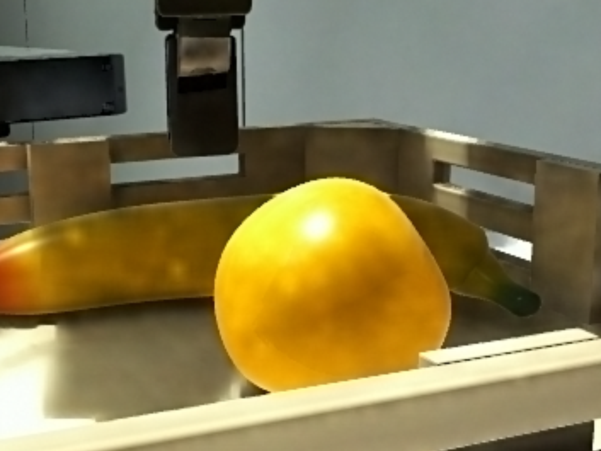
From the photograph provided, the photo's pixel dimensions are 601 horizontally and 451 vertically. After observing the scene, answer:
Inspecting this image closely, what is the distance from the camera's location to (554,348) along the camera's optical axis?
0.172 metres

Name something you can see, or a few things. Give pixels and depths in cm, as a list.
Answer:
- yellow banana [63,273]: 34.7 cm

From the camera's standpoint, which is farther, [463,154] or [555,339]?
[463,154]

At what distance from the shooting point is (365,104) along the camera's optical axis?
64.86 inches

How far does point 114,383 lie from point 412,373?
151 mm

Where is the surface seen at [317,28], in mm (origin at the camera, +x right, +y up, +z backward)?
(26, 308, -1735)

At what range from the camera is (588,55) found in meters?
1.261

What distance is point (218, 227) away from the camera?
14.36 inches

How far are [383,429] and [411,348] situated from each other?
0.118 meters

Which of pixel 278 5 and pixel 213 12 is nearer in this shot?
pixel 213 12

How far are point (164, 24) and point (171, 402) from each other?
12.0 cm

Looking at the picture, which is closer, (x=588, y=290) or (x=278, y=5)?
(x=588, y=290)

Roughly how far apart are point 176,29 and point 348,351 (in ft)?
0.423

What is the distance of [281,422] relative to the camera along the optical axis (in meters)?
0.144

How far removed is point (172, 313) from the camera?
359 millimetres

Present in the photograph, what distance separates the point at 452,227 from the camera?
0.360 m

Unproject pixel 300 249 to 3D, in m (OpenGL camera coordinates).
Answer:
(0.000, -0.006, -0.258)

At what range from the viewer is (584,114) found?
4.184 ft
